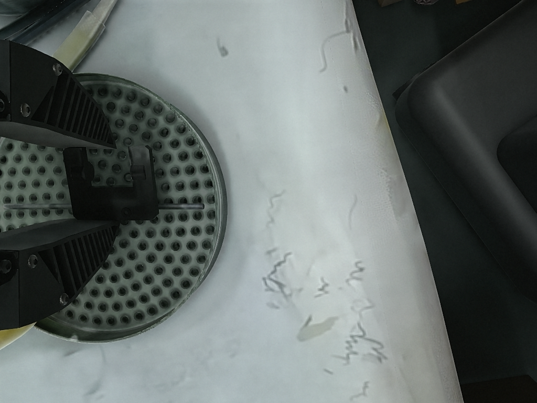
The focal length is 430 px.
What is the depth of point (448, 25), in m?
0.87
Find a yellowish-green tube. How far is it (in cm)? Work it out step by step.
Pixel: (78, 49)
Endpoints: (78, 23), (98, 38)
Apparent size = √((98 − 78)² + (38 − 23)²) = 25 px
Real size ≈ 1.1 cm
Distance from the camera = focal length × real size / apparent size = 430 × 1.1 / 25 = 18.9 cm
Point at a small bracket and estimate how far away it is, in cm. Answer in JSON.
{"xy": [138, 197], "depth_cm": 17.2}
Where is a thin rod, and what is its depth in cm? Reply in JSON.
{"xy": [15, 205], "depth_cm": 19.5}
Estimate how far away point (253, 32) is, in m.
0.19
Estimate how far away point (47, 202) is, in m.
0.20
